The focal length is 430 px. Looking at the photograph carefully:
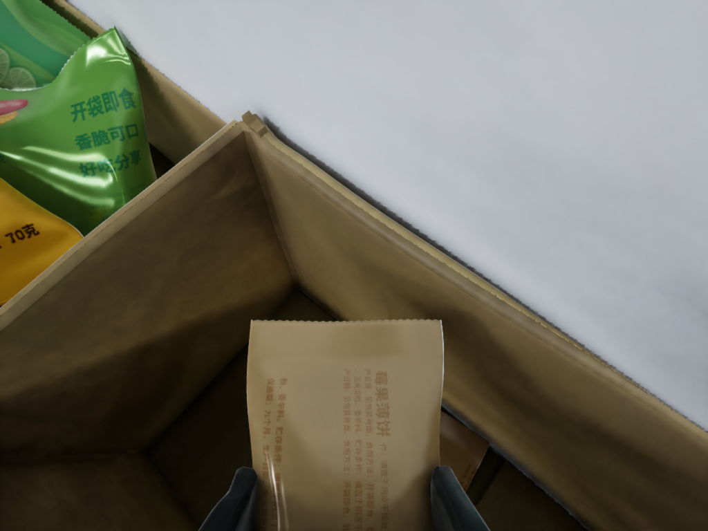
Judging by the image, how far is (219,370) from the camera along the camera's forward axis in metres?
0.302

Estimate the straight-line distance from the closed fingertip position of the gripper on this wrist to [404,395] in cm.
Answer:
3.2

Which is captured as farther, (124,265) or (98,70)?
(98,70)

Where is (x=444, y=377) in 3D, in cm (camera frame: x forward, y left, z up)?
(23.5, -5.0, -6.2)

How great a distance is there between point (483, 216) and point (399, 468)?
0.236 ft

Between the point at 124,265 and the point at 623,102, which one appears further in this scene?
the point at 124,265

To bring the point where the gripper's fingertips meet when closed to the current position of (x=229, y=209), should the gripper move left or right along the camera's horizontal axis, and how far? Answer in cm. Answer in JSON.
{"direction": "left", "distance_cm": 5.6}

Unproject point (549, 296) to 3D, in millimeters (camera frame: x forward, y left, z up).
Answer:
(122, -56, -9)

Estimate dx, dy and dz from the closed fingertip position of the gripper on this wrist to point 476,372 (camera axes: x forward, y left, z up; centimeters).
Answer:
(6.9, -5.7, 1.7)

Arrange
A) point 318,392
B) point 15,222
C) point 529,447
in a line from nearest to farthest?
point 318,392, point 15,222, point 529,447

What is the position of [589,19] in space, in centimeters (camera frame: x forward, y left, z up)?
(6.0, -3.3, 3.5)

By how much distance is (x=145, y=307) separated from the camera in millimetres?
194

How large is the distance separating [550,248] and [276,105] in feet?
0.351

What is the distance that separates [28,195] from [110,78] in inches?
3.08

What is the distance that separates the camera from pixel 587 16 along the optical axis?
60mm

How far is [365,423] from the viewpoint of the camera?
0.119 metres

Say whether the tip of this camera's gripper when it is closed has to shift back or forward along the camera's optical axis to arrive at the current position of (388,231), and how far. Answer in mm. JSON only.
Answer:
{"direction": "forward", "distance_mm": 22}

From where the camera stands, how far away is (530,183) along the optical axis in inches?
3.66

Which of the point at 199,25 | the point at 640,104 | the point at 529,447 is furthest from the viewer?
the point at 529,447

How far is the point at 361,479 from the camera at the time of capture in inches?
4.47

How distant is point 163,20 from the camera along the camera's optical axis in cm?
17.1

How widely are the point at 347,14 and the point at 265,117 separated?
0.086 m

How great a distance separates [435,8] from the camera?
0.077 metres

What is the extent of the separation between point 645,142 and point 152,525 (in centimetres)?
27.8

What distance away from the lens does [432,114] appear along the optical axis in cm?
9.9

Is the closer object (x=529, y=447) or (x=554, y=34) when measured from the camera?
(x=554, y=34)

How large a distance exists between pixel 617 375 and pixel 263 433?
0.103m
